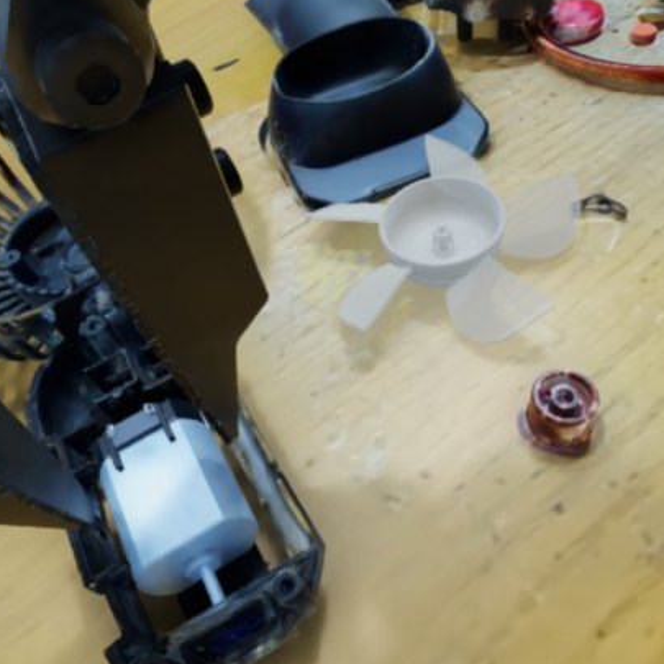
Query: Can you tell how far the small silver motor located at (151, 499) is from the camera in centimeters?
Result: 9.9
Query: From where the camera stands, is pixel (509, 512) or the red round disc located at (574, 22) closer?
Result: pixel (509, 512)
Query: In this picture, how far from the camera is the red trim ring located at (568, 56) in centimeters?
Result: 16.5
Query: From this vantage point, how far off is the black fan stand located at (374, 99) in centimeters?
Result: 15.2
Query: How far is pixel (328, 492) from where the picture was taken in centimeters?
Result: 11.4
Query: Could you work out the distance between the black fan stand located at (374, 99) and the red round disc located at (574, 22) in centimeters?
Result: 6.6
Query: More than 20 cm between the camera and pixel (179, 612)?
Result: no
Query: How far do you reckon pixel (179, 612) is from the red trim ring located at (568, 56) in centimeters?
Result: 15.6
